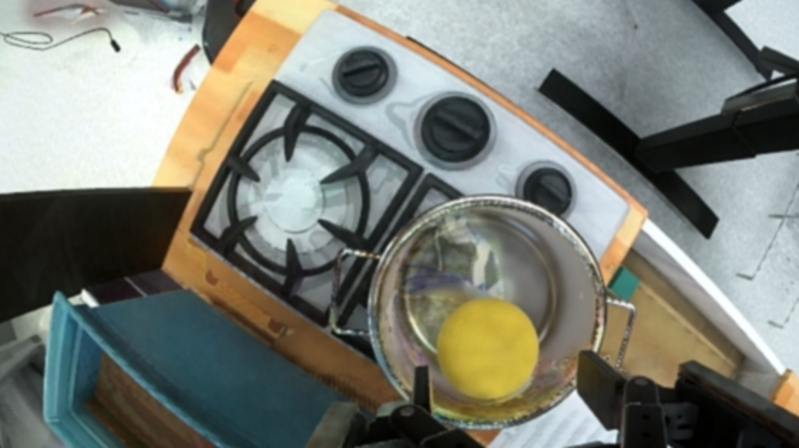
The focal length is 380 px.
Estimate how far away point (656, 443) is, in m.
0.074
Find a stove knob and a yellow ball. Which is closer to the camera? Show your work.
Stove knob: pixel (451, 132), depth: about 24.2 cm
Yellow ball: pixel (477, 363), depth: about 19.3 cm
Comparison: 19.3 < 24.2
Closer: yellow ball
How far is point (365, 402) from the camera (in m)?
0.300
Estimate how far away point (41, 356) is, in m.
0.486
